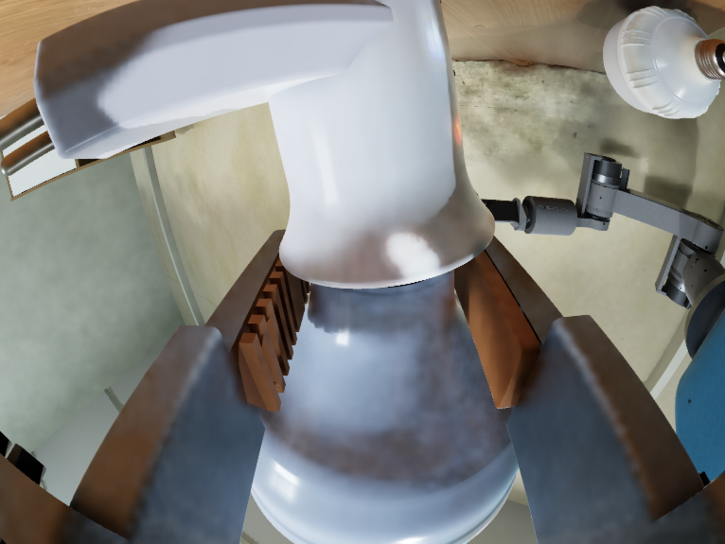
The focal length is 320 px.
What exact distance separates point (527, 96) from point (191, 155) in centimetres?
147.9

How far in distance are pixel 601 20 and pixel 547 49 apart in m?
0.231

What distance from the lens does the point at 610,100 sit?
0.450 metres

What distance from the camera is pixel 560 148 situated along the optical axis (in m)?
0.567

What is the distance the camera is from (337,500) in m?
0.049

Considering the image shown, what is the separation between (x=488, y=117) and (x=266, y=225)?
94.7cm

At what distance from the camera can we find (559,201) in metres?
0.489

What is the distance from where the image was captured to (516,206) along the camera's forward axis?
0.510m

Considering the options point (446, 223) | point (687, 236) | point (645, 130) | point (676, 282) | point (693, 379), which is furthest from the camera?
point (645, 130)

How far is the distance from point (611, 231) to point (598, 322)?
0.852ft

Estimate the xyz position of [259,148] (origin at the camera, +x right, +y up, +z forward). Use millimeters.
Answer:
(-383, 462, 1073)

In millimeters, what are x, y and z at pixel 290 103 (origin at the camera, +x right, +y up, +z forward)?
(-10, 24, 40)

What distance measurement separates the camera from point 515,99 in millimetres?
573

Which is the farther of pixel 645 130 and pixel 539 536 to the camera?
pixel 645 130

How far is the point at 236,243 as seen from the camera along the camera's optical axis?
1458mm

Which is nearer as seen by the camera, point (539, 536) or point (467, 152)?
point (539, 536)

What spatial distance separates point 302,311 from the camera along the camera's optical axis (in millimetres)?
68
